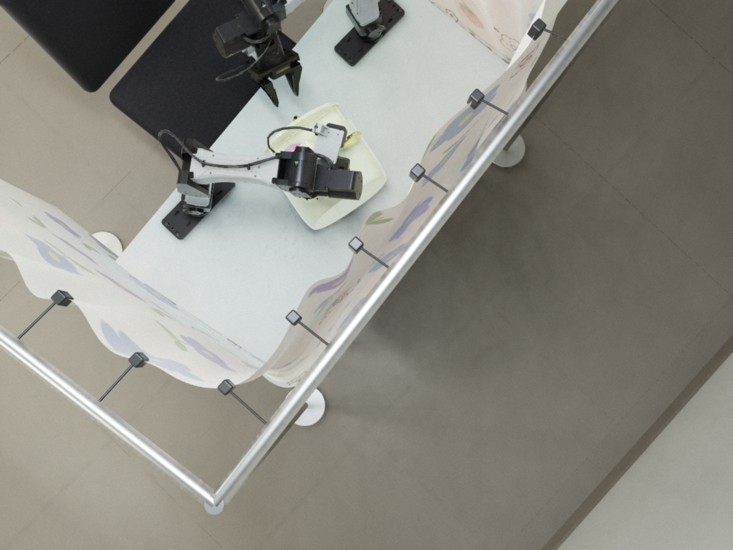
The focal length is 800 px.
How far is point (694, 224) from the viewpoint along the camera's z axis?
277.1 centimetres

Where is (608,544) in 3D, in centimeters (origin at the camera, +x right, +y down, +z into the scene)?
(69.8, 77.8, 229.6)

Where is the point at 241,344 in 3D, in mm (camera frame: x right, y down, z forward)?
(-308, 171, 1960)

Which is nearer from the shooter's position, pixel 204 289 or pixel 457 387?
pixel 204 289

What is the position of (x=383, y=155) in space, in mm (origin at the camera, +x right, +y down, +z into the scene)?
(43, -303, 2016)

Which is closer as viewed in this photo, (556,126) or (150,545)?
(150,545)

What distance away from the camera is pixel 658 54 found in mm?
2832

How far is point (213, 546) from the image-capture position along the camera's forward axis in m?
2.625

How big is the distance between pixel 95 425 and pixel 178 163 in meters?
0.931

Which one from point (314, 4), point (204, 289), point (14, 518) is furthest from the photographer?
point (314, 4)

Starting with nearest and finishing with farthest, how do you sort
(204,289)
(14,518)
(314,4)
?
(204,289) → (14,518) → (314,4)

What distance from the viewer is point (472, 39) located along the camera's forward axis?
2.053 m

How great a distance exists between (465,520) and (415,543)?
0.600ft

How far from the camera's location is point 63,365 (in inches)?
105.30

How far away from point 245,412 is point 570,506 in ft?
3.717

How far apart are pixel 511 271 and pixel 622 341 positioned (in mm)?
448

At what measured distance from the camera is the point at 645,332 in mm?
2729

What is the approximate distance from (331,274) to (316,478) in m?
0.960

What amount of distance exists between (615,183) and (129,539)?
2.042 meters

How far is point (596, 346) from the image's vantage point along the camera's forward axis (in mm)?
2720

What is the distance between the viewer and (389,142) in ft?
6.627

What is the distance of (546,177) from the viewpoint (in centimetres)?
277.7

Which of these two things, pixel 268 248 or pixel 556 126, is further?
pixel 556 126
